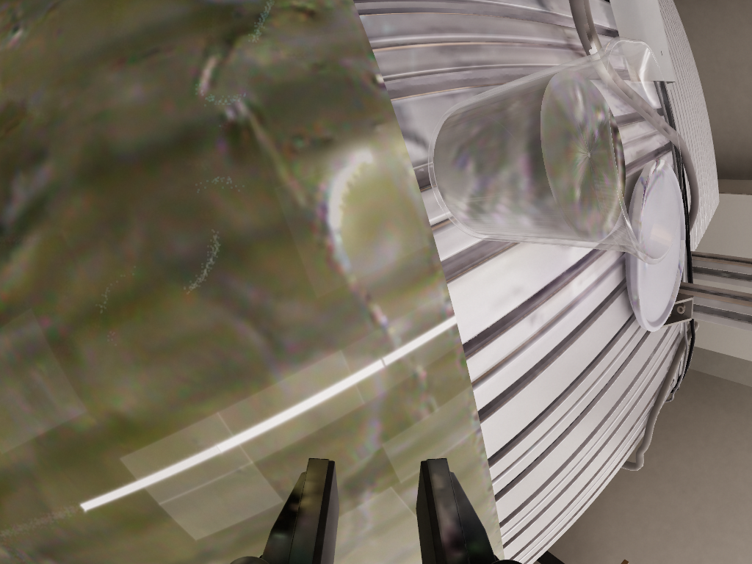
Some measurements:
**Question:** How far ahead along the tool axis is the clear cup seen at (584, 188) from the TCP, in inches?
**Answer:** 0.4

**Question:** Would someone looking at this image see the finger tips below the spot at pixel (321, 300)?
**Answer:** yes

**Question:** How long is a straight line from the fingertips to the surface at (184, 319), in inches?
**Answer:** 3.0

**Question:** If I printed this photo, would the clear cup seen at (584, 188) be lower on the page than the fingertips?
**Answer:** no

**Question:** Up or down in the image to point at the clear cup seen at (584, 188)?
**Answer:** up

